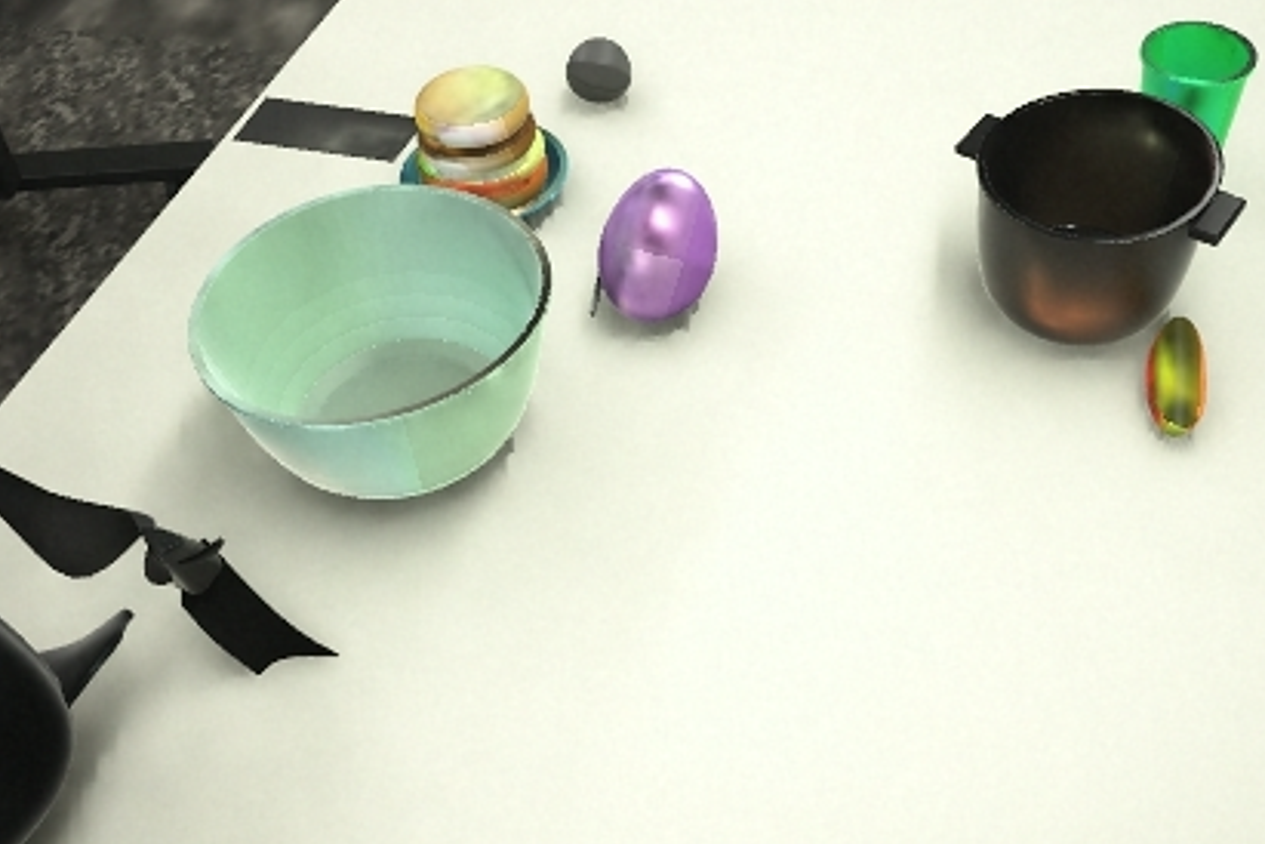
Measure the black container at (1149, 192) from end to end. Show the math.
Actual span ≈ 13.0 cm
Edges: (1081, 89), (1133, 335)
Span in the image = √((1133 − 1081)² + (335 − 89)²) = 251 px
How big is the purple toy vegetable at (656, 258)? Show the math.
Actual span ≈ 8.0 cm
Edges: (648, 322), (668, 166)
Span in the image = √((668 − 648)² + (322 − 166)²) = 157 px
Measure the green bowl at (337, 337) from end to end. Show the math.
Actual span ≈ 16.0 cm
Edges: (264, 447), (504, 208)
Span in the image = √((504 − 264)² + (447 − 208)²) = 339 px
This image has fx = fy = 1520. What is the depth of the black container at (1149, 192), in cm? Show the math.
Distance from the camera = focal length × actual span ÷ span in the image = 1520 × 13.0 ÷ 251 = 78.7 cm
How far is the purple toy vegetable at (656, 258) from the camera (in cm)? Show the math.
Distance from the camera = focal length × actual span ÷ span in the image = 1520 × 8.0 ÷ 157 = 77.5 cm
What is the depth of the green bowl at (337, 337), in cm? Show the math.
Distance from the camera = focal length × actual span ÷ span in the image = 1520 × 16.0 ÷ 339 = 71.7 cm
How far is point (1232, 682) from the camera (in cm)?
62.1
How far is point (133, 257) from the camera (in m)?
0.833
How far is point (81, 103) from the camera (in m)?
2.373
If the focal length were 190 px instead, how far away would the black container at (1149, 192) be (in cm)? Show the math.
Distance from the camera = focal length × actual span ÷ span in the image = 190 × 13.0 ÷ 251 = 9.8 cm
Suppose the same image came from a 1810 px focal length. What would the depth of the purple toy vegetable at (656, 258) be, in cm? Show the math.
Distance from the camera = focal length × actual span ÷ span in the image = 1810 × 8.0 ÷ 157 = 92.2 cm
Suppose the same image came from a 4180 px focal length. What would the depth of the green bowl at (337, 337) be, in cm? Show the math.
Distance from the camera = focal length × actual span ÷ span in the image = 4180 × 16.0 ÷ 339 = 197.3 cm
